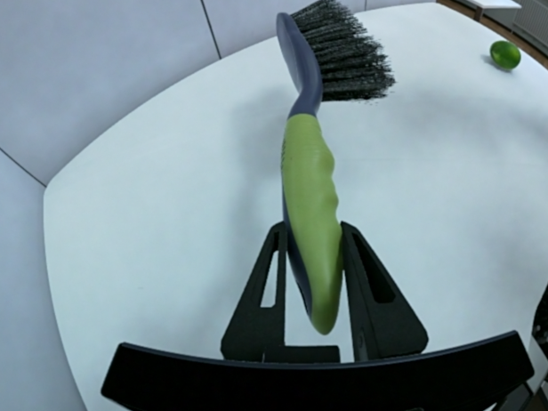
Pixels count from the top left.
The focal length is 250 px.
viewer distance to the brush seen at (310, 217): 0.112 metres
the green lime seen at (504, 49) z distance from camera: 0.289 metres
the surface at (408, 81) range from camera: 0.311 metres
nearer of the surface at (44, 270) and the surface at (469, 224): The surface at (469, 224)
